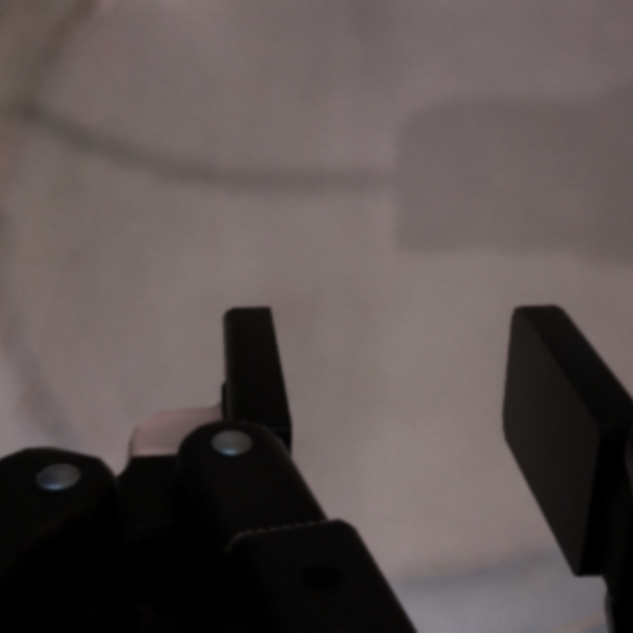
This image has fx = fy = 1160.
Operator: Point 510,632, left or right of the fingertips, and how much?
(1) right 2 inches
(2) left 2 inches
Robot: 1
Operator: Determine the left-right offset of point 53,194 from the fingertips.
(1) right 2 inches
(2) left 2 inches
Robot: 2
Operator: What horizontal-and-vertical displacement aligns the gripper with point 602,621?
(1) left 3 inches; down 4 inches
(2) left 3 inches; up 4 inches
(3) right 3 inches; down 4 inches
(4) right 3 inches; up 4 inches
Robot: 3
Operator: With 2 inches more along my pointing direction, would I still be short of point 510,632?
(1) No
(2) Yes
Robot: 2
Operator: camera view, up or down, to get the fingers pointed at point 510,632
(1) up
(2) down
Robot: 2
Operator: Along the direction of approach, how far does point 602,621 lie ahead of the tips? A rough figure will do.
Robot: 2 inches
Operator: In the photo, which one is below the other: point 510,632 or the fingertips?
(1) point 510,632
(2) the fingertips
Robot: 1
